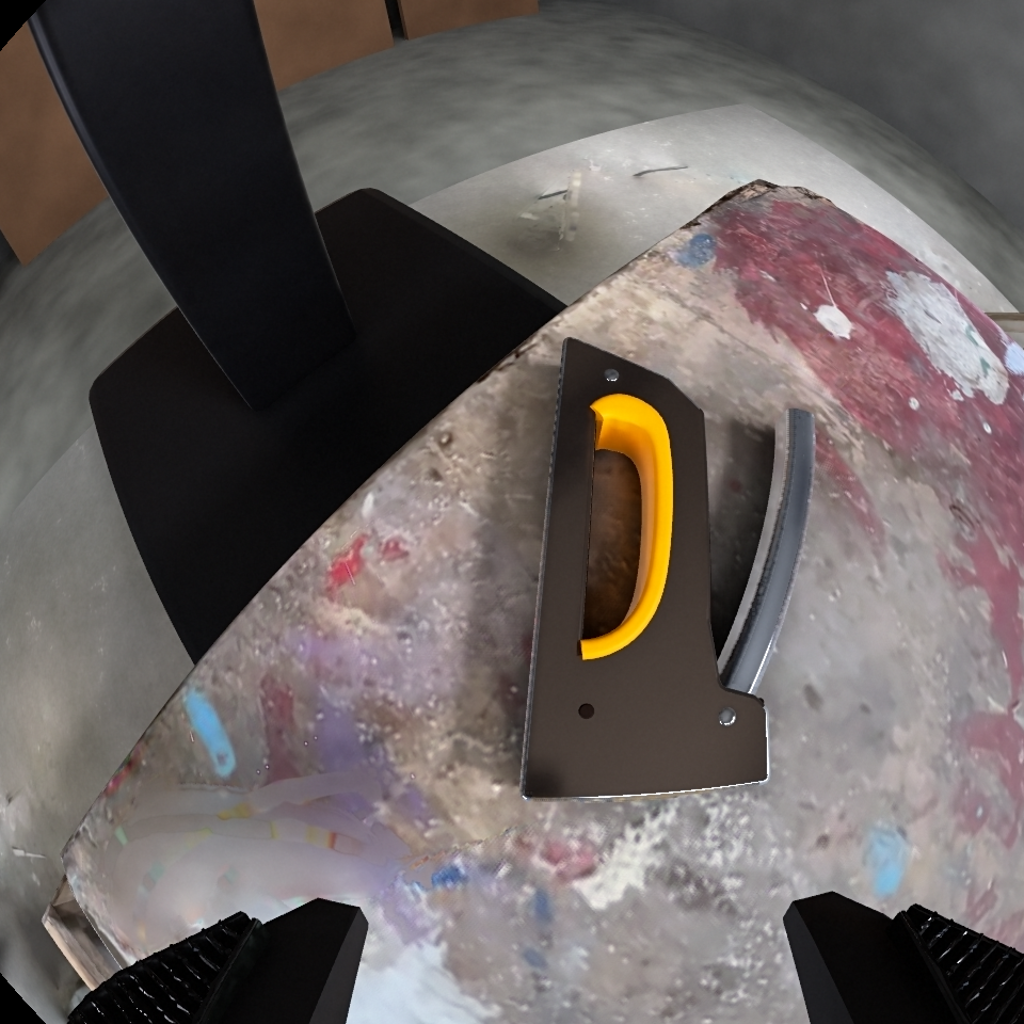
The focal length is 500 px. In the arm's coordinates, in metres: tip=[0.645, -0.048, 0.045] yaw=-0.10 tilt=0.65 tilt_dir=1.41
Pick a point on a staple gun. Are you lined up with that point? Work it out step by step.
Staple gun: at (696, 713)
Spot straight below the gripper: (561, 802)
Gap right in the picture: about 0.040 m
Gap up in the picture: about 0.030 m
Picture right, in the arm's axes = (cos(yaw), sin(yaw)) = (cos(-0.10), sin(-0.10)) = (0.995, -0.100)
Picture up, in the arm's axes = (-sin(yaw), cos(yaw)) = (0.100, 0.995)
Move = gap right * picture right + gap up * picture up = 0.040 * (0.995, -0.100) + 0.030 * (0.100, 0.995) = (0.043, 0.026) m
New position = tip + move = (0.645, -0.048) + (0.043, 0.026) = (0.688, -0.022) m
Length of the move = sqrt(0.043^2 + 0.026^2) = 0.050 m
Lined up (within 0.02 m)? 0.050 >= 0.02, so no
